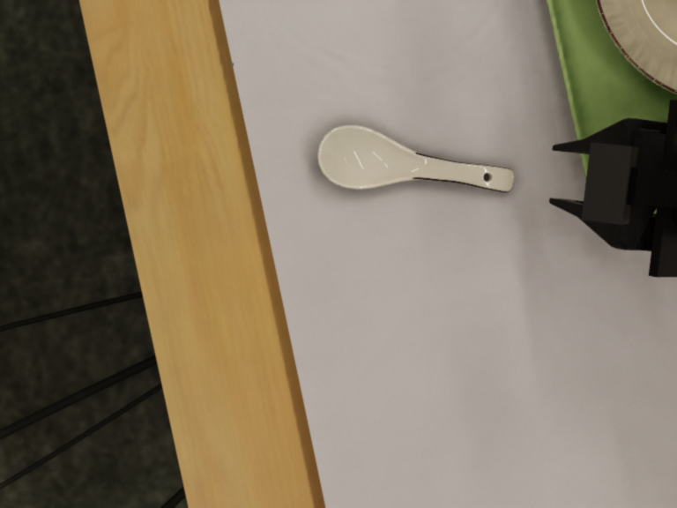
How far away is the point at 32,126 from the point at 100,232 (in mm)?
147

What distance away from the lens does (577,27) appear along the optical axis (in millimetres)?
894

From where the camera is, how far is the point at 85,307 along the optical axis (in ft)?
4.991

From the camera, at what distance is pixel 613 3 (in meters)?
0.875

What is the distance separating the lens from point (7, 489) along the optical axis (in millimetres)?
1533

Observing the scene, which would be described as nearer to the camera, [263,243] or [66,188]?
[263,243]

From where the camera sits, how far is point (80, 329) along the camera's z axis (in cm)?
152.8

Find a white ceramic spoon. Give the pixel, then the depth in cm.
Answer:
(368,151), 89.8 cm

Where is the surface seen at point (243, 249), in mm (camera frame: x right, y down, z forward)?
(-67, -3, 926)

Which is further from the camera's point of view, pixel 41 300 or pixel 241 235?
pixel 41 300

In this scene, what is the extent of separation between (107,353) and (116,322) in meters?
0.038

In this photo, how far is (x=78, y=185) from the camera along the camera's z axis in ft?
5.007

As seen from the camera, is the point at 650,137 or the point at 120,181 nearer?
the point at 650,137

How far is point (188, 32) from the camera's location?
92.6cm

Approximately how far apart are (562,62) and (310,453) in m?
0.323

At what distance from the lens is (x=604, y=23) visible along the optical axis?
2.819 feet

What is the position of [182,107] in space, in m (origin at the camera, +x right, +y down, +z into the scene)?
(-0.111, -0.104, 0.927)

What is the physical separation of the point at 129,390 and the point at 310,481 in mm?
641
